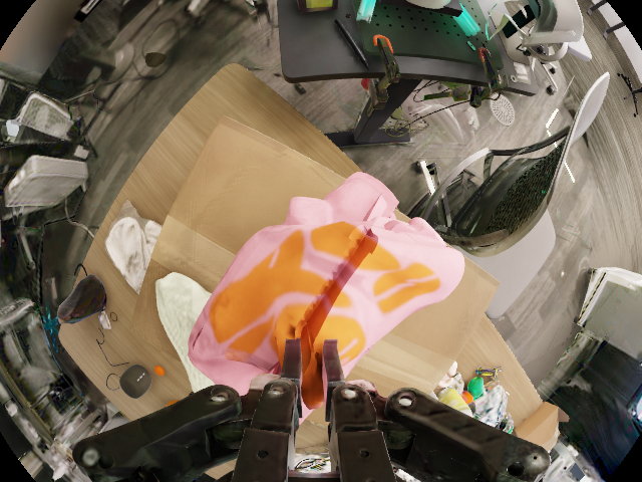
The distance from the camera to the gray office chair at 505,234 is 40.9 cm.
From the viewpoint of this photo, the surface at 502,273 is 75.0 cm away.
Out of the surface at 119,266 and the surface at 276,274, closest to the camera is the surface at 276,274.
